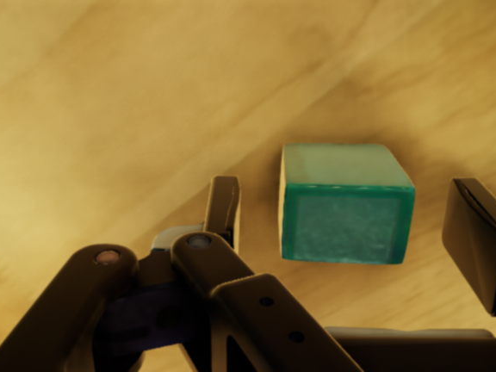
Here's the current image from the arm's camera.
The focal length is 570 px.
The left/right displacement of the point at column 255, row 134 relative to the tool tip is 2.5 cm to the left.
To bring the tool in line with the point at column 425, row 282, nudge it right.
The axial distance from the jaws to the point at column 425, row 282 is 1.3 cm.
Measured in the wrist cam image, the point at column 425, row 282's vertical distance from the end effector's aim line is 3.8 cm down.
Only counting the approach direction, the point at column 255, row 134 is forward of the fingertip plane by 1.3 cm.
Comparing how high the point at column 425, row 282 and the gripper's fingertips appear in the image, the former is lower.
